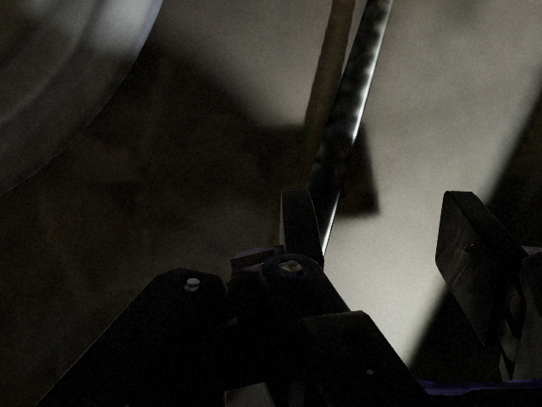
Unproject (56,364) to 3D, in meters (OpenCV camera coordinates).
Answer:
(-0.068, 0.051, 0.207)

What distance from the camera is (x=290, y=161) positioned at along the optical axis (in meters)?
0.209

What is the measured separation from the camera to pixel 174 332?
0.105 meters

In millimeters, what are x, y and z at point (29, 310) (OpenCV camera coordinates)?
(-76, 34, 206)

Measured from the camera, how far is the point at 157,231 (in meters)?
0.207

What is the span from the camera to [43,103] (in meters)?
0.160

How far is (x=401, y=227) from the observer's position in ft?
0.695

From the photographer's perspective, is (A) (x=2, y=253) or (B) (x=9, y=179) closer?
(B) (x=9, y=179)

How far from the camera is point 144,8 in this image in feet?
0.517

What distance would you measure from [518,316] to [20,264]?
0.147 metres

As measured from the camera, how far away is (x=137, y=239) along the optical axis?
0.680ft

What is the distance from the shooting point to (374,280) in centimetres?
21.2

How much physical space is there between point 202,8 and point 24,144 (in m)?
0.076

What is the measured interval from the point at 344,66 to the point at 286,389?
4.54 inches

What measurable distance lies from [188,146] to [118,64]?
0.052 metres

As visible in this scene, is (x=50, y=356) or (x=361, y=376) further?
(x=50, y=356)

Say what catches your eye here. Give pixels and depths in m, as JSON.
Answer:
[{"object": "spoon", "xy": [324, 199], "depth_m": 0.200}]
